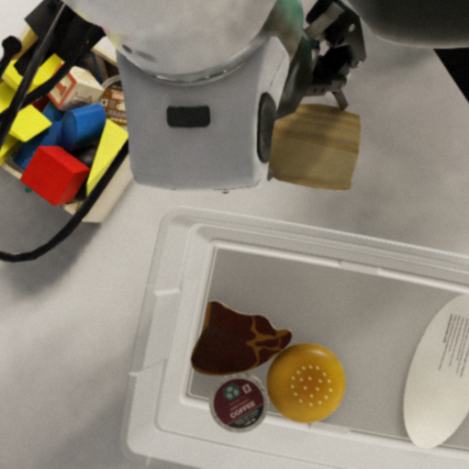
* **gripper opening for the coffee pod at pixel column 244, row 407 (cm):** 5
* **object width the red block at pixel column 47, row 165 (cm):** 4
* **the toy burger bun at pixel column 320, row 388 width, estimated (cm):** 7
* **d(the blue block at pixel column 88, row 119, the toy burger bun at pixel column 320, row 388) (cm):** 31
